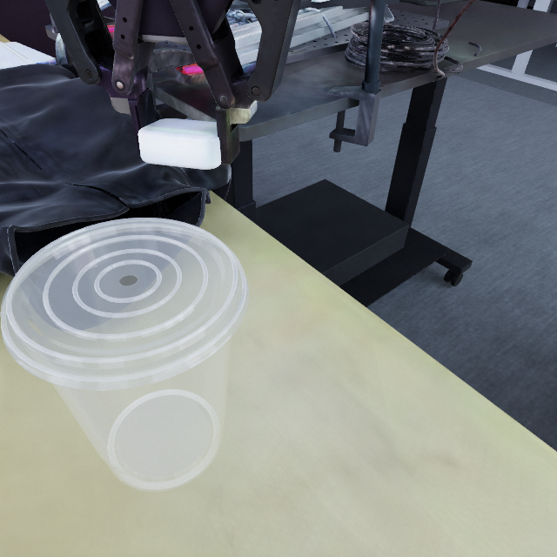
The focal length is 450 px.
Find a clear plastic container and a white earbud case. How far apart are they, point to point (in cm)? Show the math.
Clear plastic container: at (167, 320), depth ≈ 16.3 cm
White earbud case: at (190, 137), depth ≈ 26.9 cm
Offset across the image ≈ 10.0 cm
Depth offset = 26.9 − 16.3 = 10.6 cm
Straight-line distance = √(offset across the image² + depth offset²) = √(10.0² + 10.6²) = 14.6 cm
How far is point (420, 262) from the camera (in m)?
1.36
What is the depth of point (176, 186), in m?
0.38
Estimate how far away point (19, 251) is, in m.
0.37
